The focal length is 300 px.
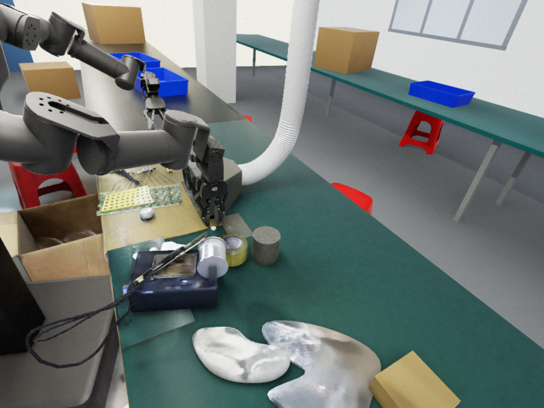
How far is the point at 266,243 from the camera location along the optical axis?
0.82 meters

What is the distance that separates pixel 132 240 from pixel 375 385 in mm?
733

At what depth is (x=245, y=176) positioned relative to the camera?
111.7 centimetres

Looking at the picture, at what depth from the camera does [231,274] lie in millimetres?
826

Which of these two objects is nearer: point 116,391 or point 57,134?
point 57,134

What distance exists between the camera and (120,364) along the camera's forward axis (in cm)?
133.6

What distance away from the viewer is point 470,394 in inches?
24.12

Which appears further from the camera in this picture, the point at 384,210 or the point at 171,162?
the point at 384,210

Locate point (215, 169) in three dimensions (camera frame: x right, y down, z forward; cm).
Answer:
(-14.5, -8.8, 77.6)

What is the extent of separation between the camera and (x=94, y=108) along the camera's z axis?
5.979 ft

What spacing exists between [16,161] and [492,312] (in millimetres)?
1087

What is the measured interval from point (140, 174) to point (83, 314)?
733mm

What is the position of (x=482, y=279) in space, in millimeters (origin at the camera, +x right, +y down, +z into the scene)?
(1343, 479, 1936)

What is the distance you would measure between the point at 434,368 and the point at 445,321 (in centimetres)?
14.5

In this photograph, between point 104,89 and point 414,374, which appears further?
point 104,89

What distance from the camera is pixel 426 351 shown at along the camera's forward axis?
2.240 ft

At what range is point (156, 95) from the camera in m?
1.27
